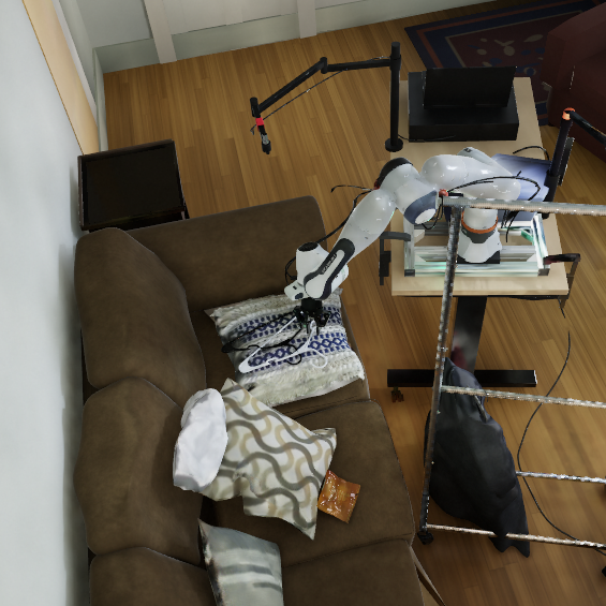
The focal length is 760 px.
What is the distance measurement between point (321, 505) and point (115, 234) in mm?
1227

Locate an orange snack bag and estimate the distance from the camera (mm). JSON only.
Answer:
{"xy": [342, 494], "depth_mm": 2463}

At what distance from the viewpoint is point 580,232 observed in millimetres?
3761

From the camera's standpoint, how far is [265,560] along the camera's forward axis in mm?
2265

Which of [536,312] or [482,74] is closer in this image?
[482,74]

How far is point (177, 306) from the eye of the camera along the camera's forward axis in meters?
2.801

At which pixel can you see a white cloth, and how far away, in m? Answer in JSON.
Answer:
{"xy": [197, 447], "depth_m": 2.284}

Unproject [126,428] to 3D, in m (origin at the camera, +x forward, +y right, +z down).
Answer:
(2.268, -0.533, 0.378)

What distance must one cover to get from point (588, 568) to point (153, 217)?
216.3cm

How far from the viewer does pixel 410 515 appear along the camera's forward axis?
244.5cm

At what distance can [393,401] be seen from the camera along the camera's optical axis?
126.07 inches

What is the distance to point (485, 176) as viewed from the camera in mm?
2338

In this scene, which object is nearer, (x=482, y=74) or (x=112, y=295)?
(x=112, y=295)

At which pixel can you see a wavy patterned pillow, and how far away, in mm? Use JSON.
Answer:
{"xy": [271, 472], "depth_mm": 2337}

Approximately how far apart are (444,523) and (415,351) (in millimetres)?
824

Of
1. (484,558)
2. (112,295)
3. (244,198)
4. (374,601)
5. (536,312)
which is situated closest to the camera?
(374,601)

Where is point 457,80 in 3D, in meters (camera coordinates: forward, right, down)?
(3.002, 0.605, -0.867)

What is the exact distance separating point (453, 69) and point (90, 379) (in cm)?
177.4

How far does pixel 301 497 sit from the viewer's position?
2.358 metres

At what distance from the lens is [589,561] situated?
274.3cm
